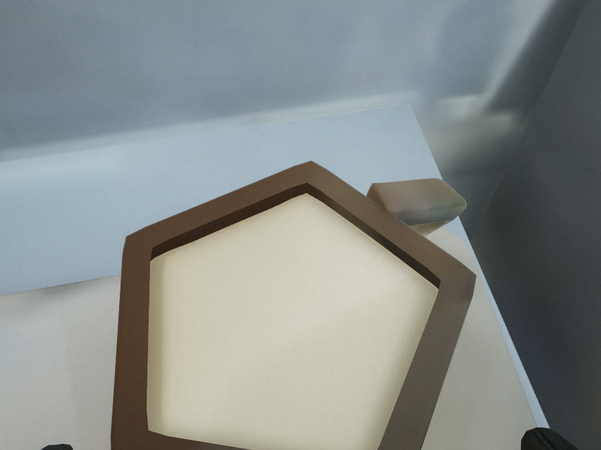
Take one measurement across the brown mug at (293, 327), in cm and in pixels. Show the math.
True size ~ 8.3 cm
Edge pixels: (118, 316), (458, 338)
Size in the image = sqrt((458 - 118)**2 + (338 - 316)**2) = 341 px
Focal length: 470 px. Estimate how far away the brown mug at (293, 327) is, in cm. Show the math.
Distance from the camera = focal length * true size / size in the image = 470 * 8.3 / 341 = 11.4 cm
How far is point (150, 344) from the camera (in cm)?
12.1
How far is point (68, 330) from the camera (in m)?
0.19
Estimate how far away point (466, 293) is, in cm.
11.6
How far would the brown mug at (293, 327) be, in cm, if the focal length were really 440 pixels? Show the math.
Distance from the camera = focal length * true size / size in the image = 440 * 8.3 / 341 = 10.7 cm
